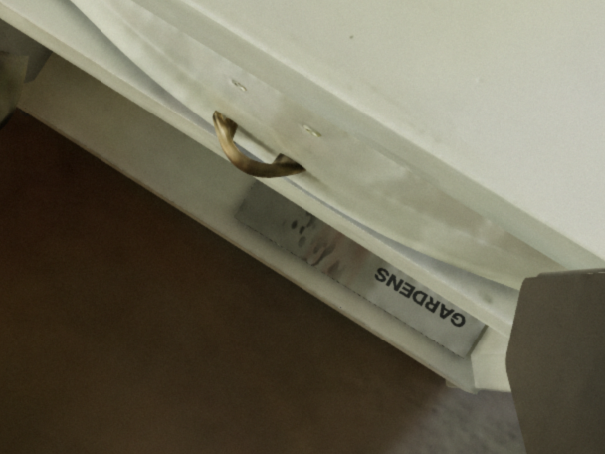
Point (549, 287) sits 10.5 centimetres from the camera.
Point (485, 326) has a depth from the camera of 94.9 centimetres.
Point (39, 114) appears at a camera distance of 94.5 centimetres.
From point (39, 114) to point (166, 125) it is 10.1 centimetres.
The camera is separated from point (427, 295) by 94.5 centimetres.
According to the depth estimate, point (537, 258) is 49.1 centimetres from the camera.
